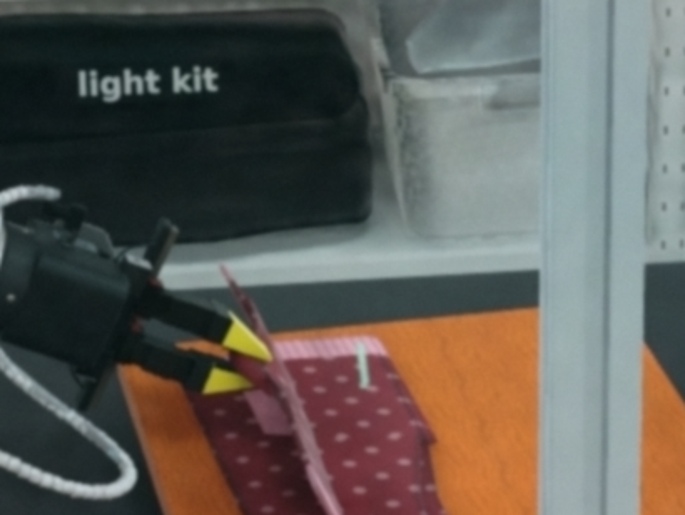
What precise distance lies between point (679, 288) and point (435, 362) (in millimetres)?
357

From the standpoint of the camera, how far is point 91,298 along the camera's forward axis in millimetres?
2119

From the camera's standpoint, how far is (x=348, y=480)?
7.154 ft

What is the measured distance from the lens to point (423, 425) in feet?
7.430

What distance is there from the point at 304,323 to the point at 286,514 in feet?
1.544

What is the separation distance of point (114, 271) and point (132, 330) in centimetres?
4.8

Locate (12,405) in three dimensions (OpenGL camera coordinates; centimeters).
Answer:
(-24.0, -10.8, -249.1)

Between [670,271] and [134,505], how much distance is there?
552 millimetres

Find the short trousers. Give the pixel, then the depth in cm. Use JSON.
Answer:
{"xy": [356, 442], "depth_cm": 223.0}

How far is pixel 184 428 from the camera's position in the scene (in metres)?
2.280

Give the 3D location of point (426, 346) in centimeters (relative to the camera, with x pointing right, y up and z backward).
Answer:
(5.9, -6.2, -239.1)

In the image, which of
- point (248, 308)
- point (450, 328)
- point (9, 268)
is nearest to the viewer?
point (9, 268)

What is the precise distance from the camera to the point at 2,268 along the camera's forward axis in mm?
2101

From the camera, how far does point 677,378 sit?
2.514 metres

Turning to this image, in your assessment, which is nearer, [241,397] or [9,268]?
[9,268]

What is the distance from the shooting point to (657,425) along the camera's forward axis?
2273 mm

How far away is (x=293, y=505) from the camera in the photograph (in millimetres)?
2167

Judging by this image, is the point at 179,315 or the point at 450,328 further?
the point at 450,328
